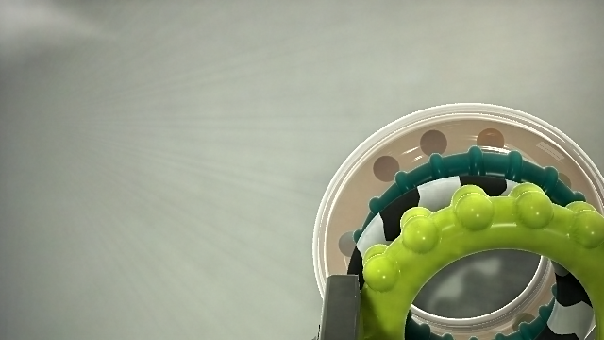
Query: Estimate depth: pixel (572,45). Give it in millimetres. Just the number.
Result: 197
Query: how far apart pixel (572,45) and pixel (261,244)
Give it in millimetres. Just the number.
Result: 106
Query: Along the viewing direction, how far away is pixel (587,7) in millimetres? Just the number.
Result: 195
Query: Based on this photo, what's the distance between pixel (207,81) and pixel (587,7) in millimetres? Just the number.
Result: 107
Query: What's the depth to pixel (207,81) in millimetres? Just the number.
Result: 209
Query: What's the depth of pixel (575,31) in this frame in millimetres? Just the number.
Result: 196
